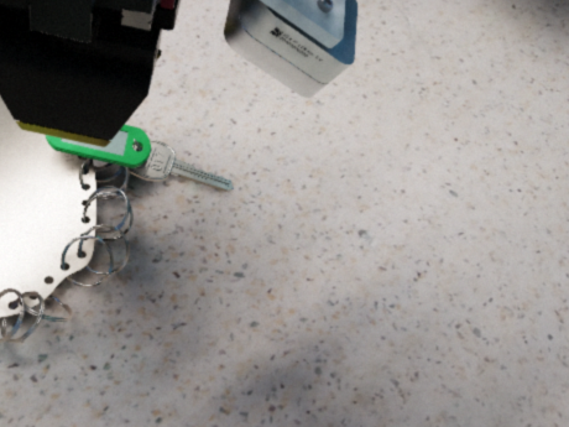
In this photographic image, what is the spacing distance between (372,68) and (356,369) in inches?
7.92

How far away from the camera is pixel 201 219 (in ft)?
1.308

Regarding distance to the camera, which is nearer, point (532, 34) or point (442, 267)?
point (442, 267)

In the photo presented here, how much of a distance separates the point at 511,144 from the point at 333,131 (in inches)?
4.29

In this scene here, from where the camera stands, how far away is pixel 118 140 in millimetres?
391

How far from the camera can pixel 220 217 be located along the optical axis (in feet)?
1.321

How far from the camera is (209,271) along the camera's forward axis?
382 mm

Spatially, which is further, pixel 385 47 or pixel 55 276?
pixel 385 47

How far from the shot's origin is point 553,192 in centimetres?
47.1

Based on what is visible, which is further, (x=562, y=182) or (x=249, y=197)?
(x=562, y=182)

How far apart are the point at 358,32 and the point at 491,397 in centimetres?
24.1

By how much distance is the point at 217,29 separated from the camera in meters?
0.483

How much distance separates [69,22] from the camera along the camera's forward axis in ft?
0.839

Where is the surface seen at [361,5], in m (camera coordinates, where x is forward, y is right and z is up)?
(0.530, 0.049, 0.131)

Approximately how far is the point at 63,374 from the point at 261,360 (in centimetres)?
8.5

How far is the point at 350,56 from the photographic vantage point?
0.293m

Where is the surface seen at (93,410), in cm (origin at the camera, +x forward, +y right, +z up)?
(32.8, -7.7, -7.9)
